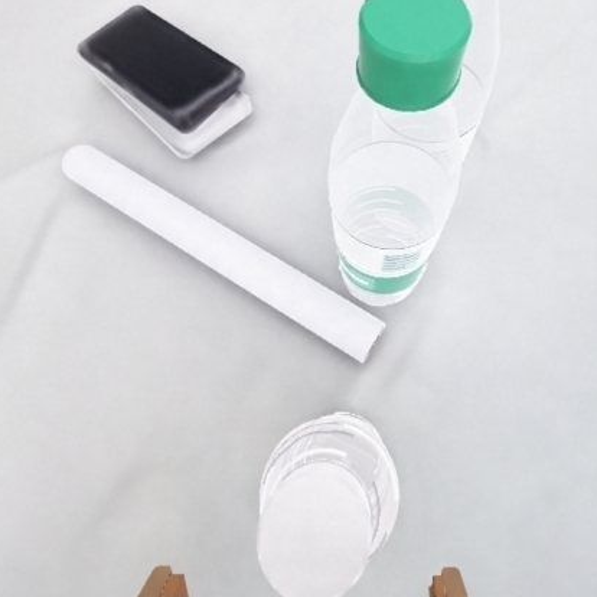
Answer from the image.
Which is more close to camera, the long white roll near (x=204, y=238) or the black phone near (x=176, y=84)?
long white roll

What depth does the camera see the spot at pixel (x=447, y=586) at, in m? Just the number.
0.085

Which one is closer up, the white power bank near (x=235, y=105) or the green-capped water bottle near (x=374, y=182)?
green-capped water bottle

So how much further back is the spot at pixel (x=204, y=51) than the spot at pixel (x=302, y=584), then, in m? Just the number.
0.251

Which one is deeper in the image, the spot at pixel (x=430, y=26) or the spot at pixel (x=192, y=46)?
spot at pixel (x=192, y=46)

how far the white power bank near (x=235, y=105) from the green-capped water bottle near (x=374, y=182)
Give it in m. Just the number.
0.266

